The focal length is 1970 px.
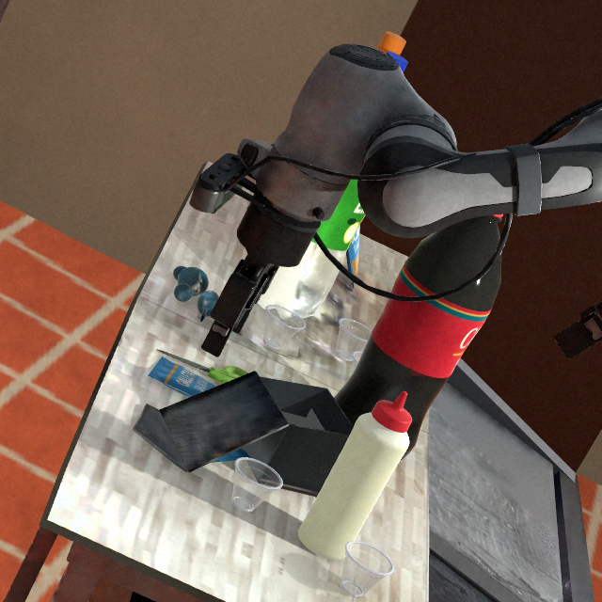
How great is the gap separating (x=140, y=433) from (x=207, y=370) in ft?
0.73

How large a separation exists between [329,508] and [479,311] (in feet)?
1.01

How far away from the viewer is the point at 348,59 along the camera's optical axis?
195.9 cm

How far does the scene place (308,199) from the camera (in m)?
2.00

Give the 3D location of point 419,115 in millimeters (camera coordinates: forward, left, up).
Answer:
(1995, -121, 189)

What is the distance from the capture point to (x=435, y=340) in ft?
6.90

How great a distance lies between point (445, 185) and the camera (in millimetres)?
1907

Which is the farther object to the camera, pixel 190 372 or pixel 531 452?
pixel 531 452

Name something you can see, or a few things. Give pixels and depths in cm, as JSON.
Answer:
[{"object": "blue cracker packet", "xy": [171, 372], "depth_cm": 214.2}, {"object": "cream squeeze bottle", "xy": [327, 530], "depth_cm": 192.9}, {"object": "clear plastic cup", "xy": [368, 570], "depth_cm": 187.0}]

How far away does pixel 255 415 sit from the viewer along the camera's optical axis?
2017 millimetres

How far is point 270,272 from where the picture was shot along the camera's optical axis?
2.09 meters

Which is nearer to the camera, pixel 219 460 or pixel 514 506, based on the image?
pixel 219 460

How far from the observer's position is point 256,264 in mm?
2042

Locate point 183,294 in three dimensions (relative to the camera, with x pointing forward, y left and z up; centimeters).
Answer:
(234.5, 14.0, 0.7)

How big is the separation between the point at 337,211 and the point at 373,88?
1.436 ft

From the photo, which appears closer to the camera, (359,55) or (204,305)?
(359,55)

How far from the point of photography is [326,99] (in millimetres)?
1966

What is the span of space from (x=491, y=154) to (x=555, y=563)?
0.87m
